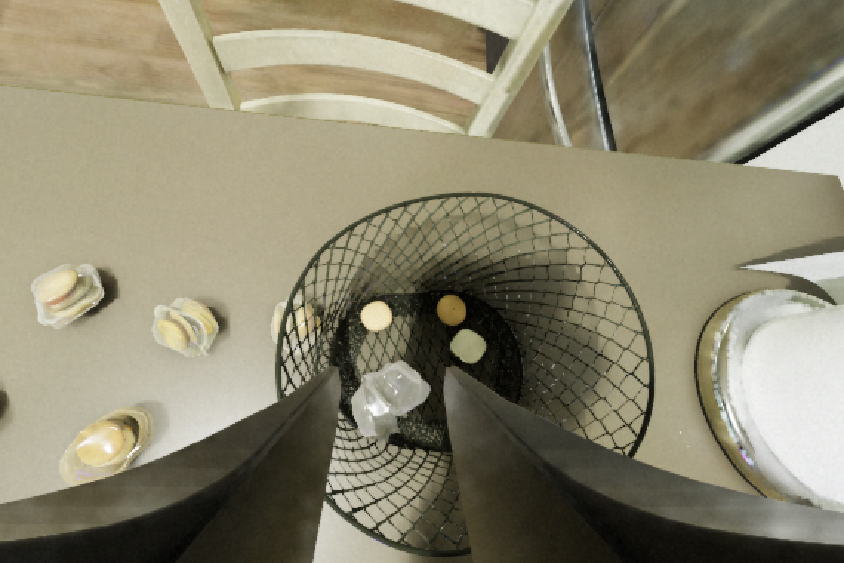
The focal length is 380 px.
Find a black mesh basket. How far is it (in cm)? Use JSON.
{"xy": [493, 313], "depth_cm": 31.0}
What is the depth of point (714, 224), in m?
0.369
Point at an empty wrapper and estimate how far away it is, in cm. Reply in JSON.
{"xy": [376, 421], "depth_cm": 27.2}
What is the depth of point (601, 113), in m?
0.731
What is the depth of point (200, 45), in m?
0.459
